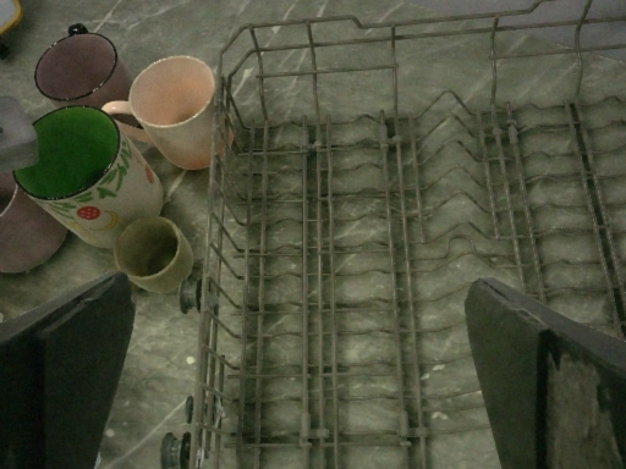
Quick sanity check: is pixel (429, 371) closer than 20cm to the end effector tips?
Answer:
No.
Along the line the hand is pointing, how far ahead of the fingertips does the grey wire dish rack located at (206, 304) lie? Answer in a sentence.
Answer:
The axial distance from the jaws to the grey wire dish rack is 15.2cm.
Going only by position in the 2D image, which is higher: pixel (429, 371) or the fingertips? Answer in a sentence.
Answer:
In the 2D image, the fingertips appear higher than pixel (429, 371).
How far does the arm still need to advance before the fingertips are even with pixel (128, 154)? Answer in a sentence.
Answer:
Depth-wise, along the approach, pixel (128, 154) lies in front of the fingers by 29.9cm.
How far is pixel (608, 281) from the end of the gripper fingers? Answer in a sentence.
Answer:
Pixel (608, 281) is located 44.2cm from the end effector's fingertips.
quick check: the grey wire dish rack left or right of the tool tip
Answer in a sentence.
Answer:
For alignment with the grey wire dish rack, the direction of travel is left.
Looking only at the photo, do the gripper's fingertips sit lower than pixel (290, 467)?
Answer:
No.
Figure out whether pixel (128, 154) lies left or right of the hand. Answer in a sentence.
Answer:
Relative to the end effector, pixel (128, 154) falls on the left.
